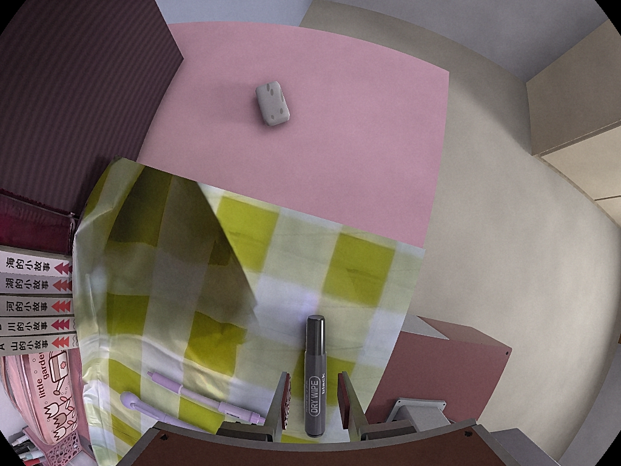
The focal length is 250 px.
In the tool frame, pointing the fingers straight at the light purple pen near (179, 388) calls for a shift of 136 millimeters left and 42 millimeters down.
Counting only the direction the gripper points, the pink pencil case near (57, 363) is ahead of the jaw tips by 12 millimeters.
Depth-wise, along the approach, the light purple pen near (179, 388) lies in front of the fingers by 36 millimeters.
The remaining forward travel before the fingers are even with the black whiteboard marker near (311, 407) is 24 millimeters.
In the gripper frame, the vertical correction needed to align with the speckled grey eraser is 240 millimeters up.
